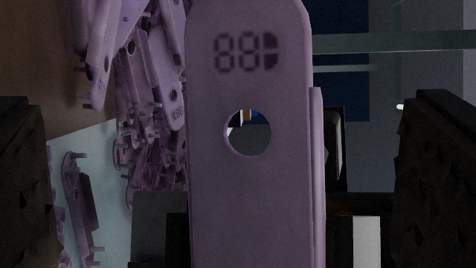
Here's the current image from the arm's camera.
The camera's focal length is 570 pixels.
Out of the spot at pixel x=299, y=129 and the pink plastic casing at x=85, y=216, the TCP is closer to the spot at pixel x=299, y=129.
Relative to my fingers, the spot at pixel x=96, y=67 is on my left.
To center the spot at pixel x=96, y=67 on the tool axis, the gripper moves 80 mm to the left and 45 mm down.
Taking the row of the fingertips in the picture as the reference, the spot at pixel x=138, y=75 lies above it.
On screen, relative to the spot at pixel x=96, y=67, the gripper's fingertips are lower.
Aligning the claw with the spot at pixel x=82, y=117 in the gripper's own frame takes 99 mm to the left and 89 mm down.
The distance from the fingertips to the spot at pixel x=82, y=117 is 338 mm.
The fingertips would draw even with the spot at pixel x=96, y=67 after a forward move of 278 mm.
